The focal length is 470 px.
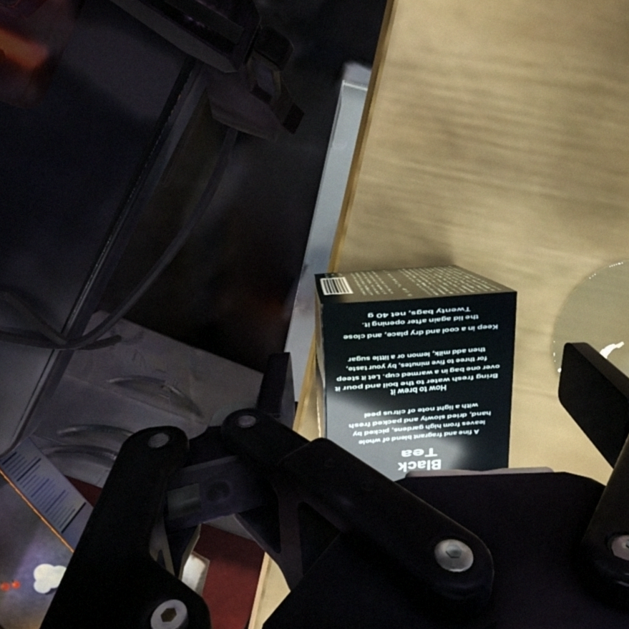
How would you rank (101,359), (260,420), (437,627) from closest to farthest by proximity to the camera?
(437,627), (260,420), (101,359)

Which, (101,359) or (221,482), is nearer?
(221,482)

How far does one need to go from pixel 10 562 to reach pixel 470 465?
1.333ft

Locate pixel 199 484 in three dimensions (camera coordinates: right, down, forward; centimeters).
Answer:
(-2.6, 3.8, 10.7)

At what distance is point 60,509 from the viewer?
41.0 centimetres

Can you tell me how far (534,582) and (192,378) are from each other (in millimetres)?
799

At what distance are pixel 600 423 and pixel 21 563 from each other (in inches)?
17.79

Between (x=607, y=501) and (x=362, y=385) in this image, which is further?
(x=362, y=385)

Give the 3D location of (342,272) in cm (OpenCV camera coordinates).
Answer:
(1.3, -1.9, 21.9)

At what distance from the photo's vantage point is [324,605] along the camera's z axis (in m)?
0.07

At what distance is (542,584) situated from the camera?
0.233 feet

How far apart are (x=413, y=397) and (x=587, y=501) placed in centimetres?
8.5

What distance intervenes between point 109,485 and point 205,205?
112 millimetres

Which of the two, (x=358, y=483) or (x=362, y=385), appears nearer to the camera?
(x=358, y=483)

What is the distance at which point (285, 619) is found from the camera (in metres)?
0.07

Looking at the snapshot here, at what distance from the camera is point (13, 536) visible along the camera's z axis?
0.39 m

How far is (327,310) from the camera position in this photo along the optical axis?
0.522 ft

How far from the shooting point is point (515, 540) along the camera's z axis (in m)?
0.08

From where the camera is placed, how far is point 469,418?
17.2 centimetres

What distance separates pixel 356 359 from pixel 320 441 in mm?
70

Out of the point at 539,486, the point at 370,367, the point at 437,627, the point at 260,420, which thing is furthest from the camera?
the point at 370,367

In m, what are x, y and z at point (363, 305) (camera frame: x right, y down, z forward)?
(0.017, -0.003, 0.159)

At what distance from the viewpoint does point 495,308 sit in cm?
16.3
